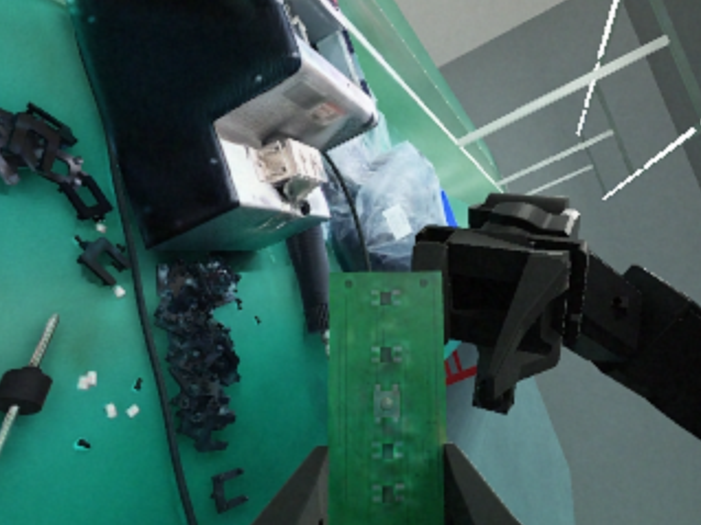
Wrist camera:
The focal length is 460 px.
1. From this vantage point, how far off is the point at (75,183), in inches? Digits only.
11.2
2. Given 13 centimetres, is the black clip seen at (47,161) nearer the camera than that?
Nope.
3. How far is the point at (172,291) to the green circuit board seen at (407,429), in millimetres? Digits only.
247
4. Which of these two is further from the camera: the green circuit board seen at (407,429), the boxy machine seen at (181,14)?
boxy machine
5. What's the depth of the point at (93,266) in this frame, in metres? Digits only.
0.273
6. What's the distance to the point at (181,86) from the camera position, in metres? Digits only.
0.297
